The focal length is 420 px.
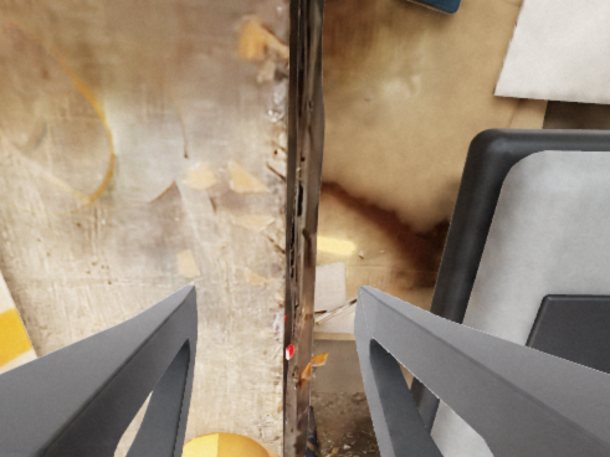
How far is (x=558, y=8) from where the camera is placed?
538mm

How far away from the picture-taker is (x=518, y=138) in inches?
19.71

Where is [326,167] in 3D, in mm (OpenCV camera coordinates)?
(26, -84, 590)

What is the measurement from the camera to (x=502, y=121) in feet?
1.958

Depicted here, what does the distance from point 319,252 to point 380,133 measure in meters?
0.194

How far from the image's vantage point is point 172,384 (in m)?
0.091

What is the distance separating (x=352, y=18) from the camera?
516mm

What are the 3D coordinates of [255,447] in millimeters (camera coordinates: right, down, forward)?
(-51, 223, 418)

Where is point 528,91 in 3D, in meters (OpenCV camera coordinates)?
(0.277, -0.172, 0.575)

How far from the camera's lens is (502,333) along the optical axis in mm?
503

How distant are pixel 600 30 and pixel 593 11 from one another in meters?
0.025

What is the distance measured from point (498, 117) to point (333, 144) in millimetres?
218

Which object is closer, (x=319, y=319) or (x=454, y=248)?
(x=454, y=248)

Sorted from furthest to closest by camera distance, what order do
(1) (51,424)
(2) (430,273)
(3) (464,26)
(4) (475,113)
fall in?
(2) (430,273) → (4) (475,113) → (3) (464,26) → (1) (51,424)

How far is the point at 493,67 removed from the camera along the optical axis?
56.5 cm

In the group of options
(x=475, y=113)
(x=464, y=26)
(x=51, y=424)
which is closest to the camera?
(x=51, y=424)

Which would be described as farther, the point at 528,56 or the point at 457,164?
the point at 457,164

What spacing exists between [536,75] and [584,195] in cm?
21.2

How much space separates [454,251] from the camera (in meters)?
0.569

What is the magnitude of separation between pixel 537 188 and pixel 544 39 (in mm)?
226

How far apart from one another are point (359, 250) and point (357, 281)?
57 millimetres

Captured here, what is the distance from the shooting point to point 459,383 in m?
0.063

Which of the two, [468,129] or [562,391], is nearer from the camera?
[562,391]
